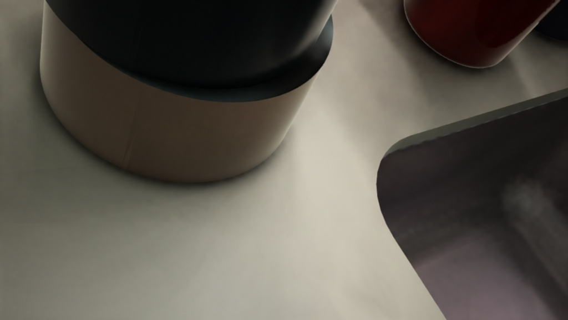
How much farther into the scene does the spot at pixel (x=457, y=169) lie than the spot at pixel (x=250, y=269) (inches)? Return JSON.
=> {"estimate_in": 6.9}
If you measured from the camera, would the spot at pixel (x=330, y=16) or the spot at pixel (x=529, y=317) be closer? Return JSON.
=> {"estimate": "spot at pixel (x=330, y=16)"}
Estimate how far from the lens the spot at pixel (x=247, y=35) is. (in inches) Return JSON.
=> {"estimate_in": 7.9}
What depth does the camera see the spot at pixel (x=30, y=3) at (inches)? Return JSON.
=> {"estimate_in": 11.1}
What is the distance between the camera and the spot at pixel (x=435, y=316) (inches)? Return JSON.
=> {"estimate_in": 10.2}
Length of the straight line joining the spot at pixel (x=457, y=169) and the spot at pixel (x=435, y=316) (inches)? Return JSON.
=> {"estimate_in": 6.9}
